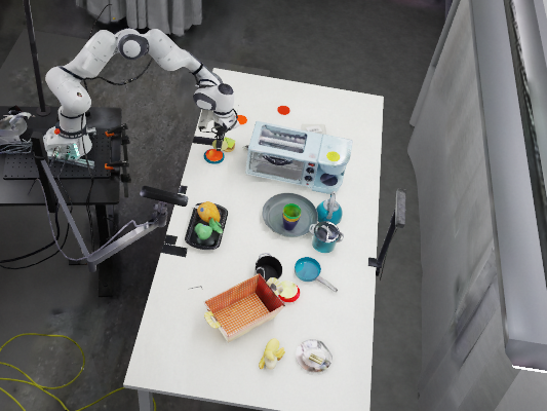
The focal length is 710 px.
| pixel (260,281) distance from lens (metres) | 2.88 |
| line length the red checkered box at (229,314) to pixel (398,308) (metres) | 1.35 |
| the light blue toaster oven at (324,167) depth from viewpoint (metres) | 3.20 |
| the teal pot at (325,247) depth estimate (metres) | 3.06 |
